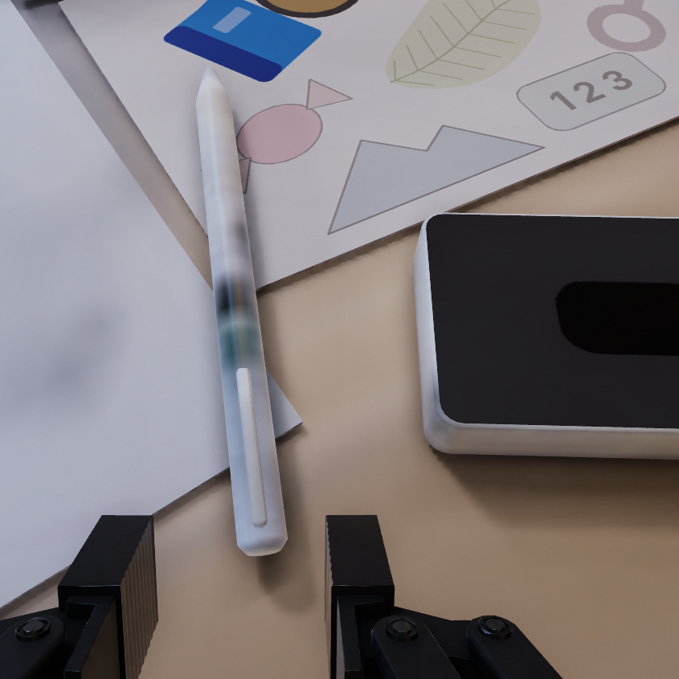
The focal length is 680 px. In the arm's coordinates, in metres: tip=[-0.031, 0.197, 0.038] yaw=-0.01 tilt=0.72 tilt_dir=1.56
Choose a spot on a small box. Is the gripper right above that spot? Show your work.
Small box: pixel (498, 380)
Going straight down, the gripper lands at: (256, 611)
Offset right in the image: about 0.053 m
Offset up in the image: about 0.045 m
Image right, in the arm's axes = (cos(yaw), sin(yaw)) = (cos(-0.01), sin(-0.01)) = (1.000, -0.010)
Image up, in the arm's axes = (-sin(yaw), cos(yaw)) = (0.010, 1.000)
Move = offset right * image right + offset up * image up = 0.053 * (1.000, -0.010) + 0.045 * (0.010, 1.000) = (0.053, 0.044) m
New position = tip + move = (-0.031, 0.197) + (0.053, 0.044) = (0.022, 0.241) m
Length of the move = sqrt(0.053^2 + 0.044^2) = 0.069 m
Lined up (within 0.02 m)? 0.069 >= 0.02, so no
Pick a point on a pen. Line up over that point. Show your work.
Pen: pixel (223, 190)
Going straight down, the gripper lands at: (256, 611)
Offset right in the image: about -0.011 m
Offset up in the image: about 0.103 m
Image right, in the arm's axes = (cos(yaw), sin(yaw)) = (cos(-0.01), sin(-0.01)) = (1.000, -0.010)
Image up, in the arm's axes = (-sin(yaw), cos(yaw)) = (0.010, 1.000)
Move = offset right * image right + offset up * image up = -0.011 * (1.000, -0.010) + 0.103 * (0.010, 1.000) = (-0.010, 0.103) m
New position = tip + move = (-0.031, 0.197) + (-0.010, 0.103) = (-0.041, 0.300) m
Length of the move = sqrt((-0.010)^2 + 0.103^2) = 0.103 m
Lined up before moving (within 0.02 m)? 0.103 >= 0.02, so no
